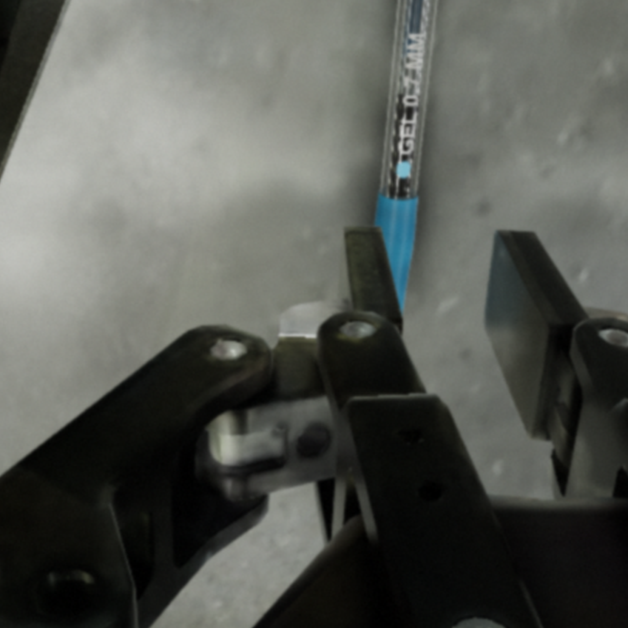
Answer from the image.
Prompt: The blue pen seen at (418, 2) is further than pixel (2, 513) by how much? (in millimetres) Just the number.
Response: 123

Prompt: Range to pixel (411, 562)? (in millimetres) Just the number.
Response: 83

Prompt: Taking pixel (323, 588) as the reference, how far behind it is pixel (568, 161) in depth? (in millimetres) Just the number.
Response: 163

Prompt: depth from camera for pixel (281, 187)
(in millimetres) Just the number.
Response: 252

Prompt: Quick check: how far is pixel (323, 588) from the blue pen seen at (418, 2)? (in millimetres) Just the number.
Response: 165

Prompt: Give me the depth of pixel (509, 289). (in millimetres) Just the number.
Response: 157

